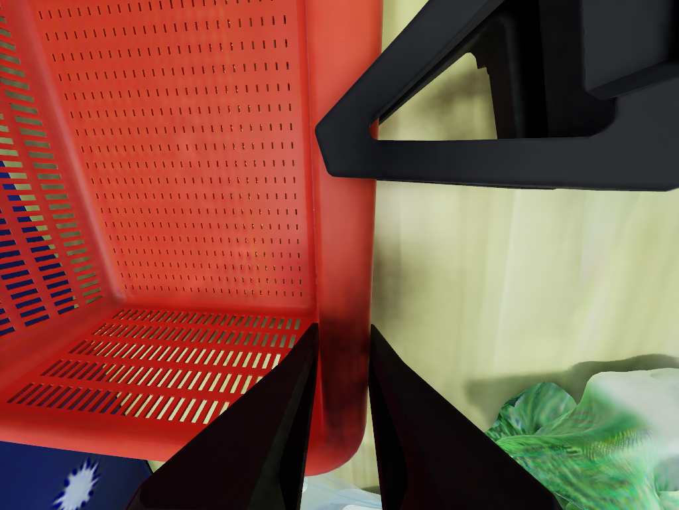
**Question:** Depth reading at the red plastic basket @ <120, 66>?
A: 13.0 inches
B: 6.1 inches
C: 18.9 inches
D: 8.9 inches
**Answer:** B

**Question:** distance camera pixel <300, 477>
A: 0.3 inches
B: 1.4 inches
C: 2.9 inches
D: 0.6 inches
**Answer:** C

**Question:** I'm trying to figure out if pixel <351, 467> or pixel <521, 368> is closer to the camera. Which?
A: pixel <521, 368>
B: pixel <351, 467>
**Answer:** A

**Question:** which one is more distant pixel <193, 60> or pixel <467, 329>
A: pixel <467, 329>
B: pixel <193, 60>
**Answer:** A

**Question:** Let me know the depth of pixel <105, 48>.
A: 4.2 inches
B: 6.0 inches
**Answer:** B

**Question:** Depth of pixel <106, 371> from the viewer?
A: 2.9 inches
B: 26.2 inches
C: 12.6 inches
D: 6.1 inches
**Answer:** D

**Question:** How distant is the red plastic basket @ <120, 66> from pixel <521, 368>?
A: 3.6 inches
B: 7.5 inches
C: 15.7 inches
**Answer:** C

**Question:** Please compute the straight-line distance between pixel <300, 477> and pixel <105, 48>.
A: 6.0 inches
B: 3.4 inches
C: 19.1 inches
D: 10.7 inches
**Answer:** D

